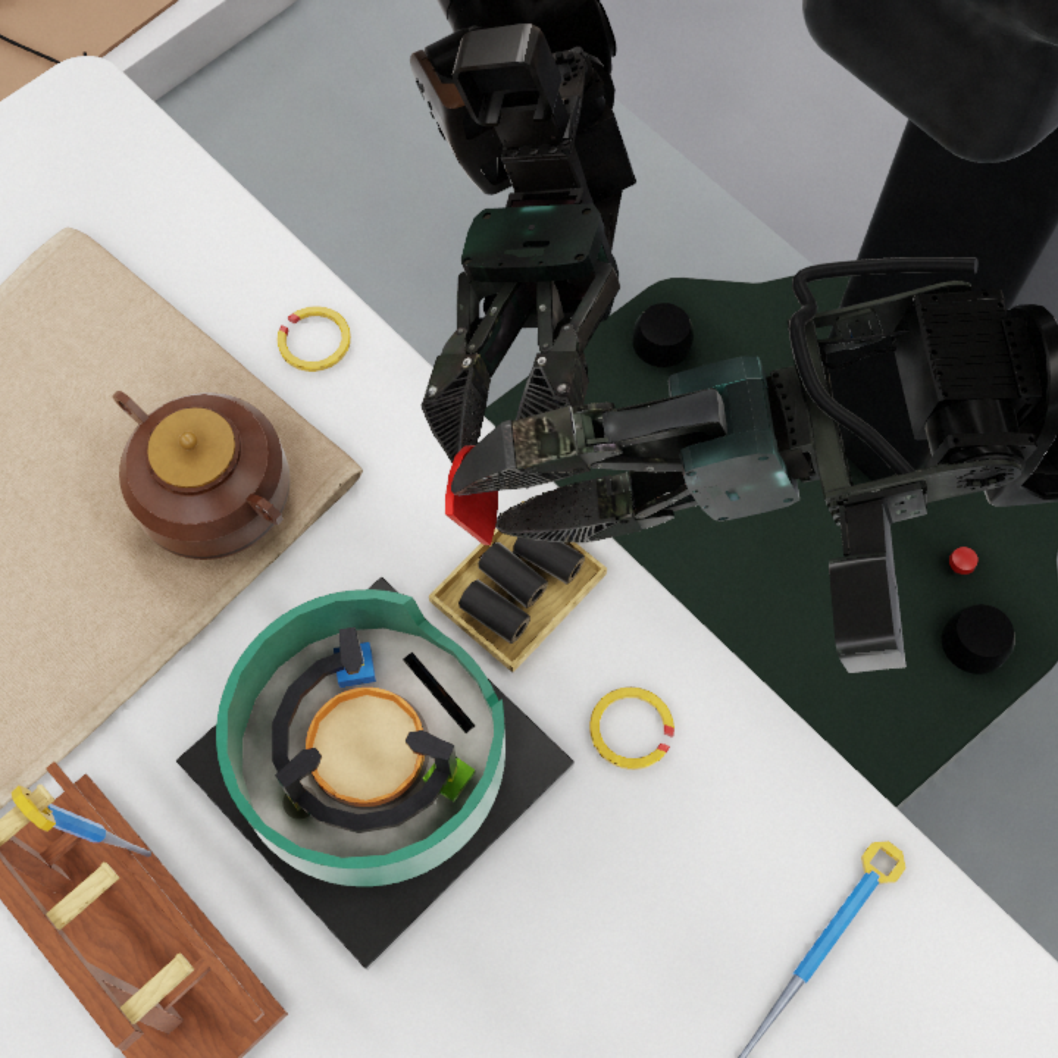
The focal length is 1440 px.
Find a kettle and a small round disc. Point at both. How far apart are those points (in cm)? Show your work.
Kettle: at (185, 454), depth ≈ 98.5 cm
Small round disc: at (354, 720), depth ≈ 93.0 cm
Offset in the image plane ≈ 21.2 cm
Depth offset = 98.5 - 93.0 = 5.5 cm
Total distance = √(offset in the image plane² + depth offset²) = √(21.2² + 5.5²) = 21.9 cm
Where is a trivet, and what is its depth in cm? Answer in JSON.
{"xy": [279, 758], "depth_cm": 90.2}
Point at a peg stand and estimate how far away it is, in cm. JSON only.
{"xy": [131, 977], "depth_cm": 91.1}
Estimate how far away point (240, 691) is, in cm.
90.2
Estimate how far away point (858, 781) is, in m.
0.958
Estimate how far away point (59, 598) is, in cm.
102.3
